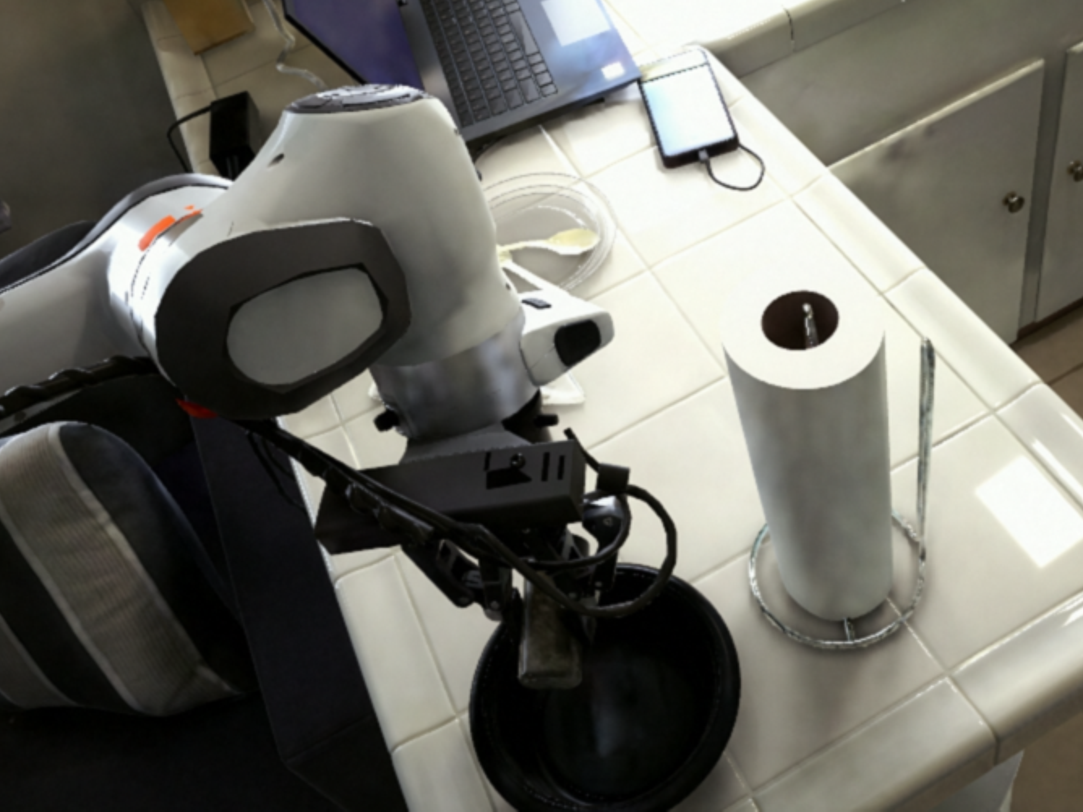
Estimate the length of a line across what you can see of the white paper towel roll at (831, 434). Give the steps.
Actual size ≈ 8.6 cm
Opposite edges: (749, 454), (888, 422)
Apparent size = sqrt((888 - 749)^2 + (454 - 422)^2) = 143 px
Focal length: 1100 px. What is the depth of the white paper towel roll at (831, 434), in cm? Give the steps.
Distance = focal length * actual size / apparent size = 1100 * 8.6 / 143 = 66.2 cm
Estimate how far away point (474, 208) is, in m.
0.544
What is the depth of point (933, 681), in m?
0.741
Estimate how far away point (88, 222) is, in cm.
146.1
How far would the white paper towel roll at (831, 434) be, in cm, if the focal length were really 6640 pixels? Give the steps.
Distance = focal length * actual size / apparent size = 6640 * 8.6 / 143 = 399.3 cm
